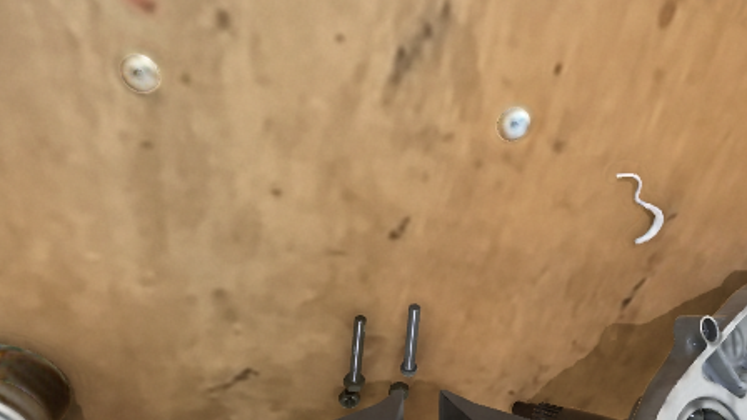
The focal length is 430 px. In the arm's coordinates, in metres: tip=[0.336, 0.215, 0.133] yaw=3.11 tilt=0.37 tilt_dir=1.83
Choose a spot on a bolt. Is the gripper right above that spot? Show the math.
Bolt: pixel (411, 340)
Where the gripper would land: (403, 313)
Error right in the picture ≈ 0.003 m
Error up in the picture ≈ -0.012 m
Picture right, in the arm's axes = (cos(yaw), sin(yaw)) = (cos(3.11), sin(3.11)) = (-1.000, 0.032)
Picture up, in the arm's axes = (-sin(yaw), cos(yaw)) = (-0.032, -1.000)
Move = error right · picture right + error up · picture up = 0.003 · (-1.000, 0.032) + (-0.012) · (-0.032, -1.000) = (-0.003, 0.012) m
Goal = tip + move = (0.336, 0.215) + (-0.003, 0.012) = (0.333, 0.227) m
Length of the move = √((-0.003)² + 0.012²) = 0.012 m
Lined up (within 0.02 m)? 0.012 < 0.02, so yes
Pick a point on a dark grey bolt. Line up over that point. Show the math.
Dark grey bolt: pixel (352, 380)
Where the gripper would land: (403, 313)
Error right in the picture ≈ -0.027 m
Error up in the picture ≈ -0.034 m
Picture right, in the arm's axes = (cos(yaw), sin(yaw)) = (cos(3.11), sin(3.11)) = (-1.000, 0.032)
Picture up, in the arm's axes = (-sin(yaw), cos(yaw)) = (-0.032, -1.000)
Move = error right · picture right + error up · picture up = -0.027 · (-1.000, 0.032) + (-0.034) · (-0.032, -1.000) = (0.028, 0.033) m
Goal = tip + move = (0.336, 0.215) + (0.028, 0.033) = (0.364, 0.248) m
Length of the move = √(0.028² + 0.033²) = 0.043 m
Lined up already (within 0.02 m)? 0.043 ≥ 0.02, so no
